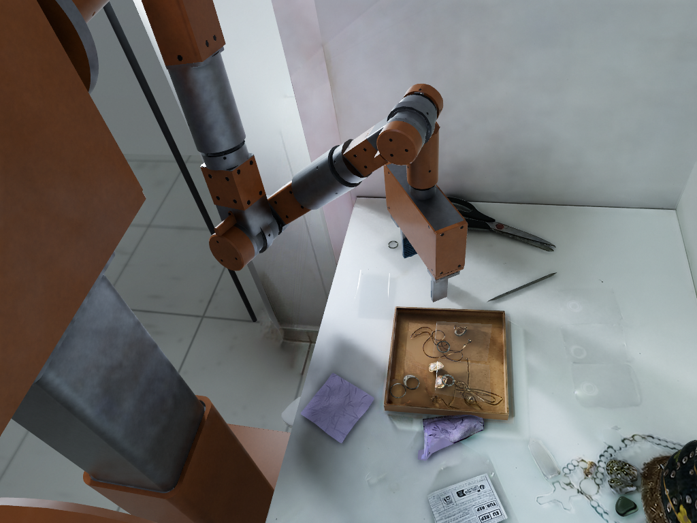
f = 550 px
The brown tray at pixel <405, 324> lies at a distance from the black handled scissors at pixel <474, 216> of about 24.3 cm.
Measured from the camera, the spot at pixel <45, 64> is 41.9 cm away.
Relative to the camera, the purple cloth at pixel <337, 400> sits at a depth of 75.9 cm.
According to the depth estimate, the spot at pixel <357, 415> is 74.0 cm from the camera.
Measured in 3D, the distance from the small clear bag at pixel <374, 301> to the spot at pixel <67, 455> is 46.2 cm.
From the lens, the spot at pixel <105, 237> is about 50.0 cm away.
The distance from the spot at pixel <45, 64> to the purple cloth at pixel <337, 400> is 53.1 cm.
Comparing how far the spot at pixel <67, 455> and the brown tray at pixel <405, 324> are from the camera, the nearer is the spot at pixel <67, 455>.
